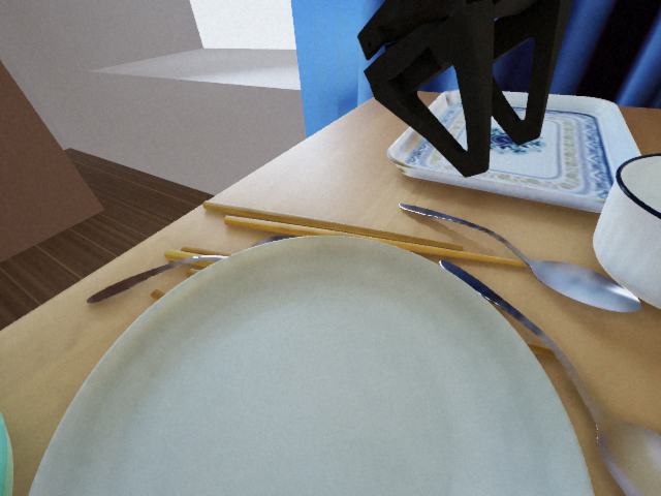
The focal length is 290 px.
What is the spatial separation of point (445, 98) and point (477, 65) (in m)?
0.389

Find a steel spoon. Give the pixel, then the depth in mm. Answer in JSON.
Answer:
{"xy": [567, 285], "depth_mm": 185}

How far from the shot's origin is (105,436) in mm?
122

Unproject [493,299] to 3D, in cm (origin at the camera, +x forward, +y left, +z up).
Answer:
(16.9, -9.6, -3.0)

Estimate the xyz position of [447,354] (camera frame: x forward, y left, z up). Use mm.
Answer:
(141, -58, -53)

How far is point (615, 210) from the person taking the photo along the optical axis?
17.1 centimetres

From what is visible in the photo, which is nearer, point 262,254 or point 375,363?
point 375,363

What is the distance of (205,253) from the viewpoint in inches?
8.74

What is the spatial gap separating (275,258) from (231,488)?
11.2 centimetres

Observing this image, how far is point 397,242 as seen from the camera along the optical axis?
0.720 feet

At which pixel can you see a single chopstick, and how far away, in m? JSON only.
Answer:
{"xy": [265, 213], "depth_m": 0.260}

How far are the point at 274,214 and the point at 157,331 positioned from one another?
136 millimetres

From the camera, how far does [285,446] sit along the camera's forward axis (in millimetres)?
121

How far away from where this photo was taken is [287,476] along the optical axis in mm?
114

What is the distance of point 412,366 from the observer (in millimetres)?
140

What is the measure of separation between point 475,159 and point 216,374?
18.1 cm

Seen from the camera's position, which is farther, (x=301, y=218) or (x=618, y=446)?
(x=301, y=218)

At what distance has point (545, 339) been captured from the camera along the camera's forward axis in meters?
0.144
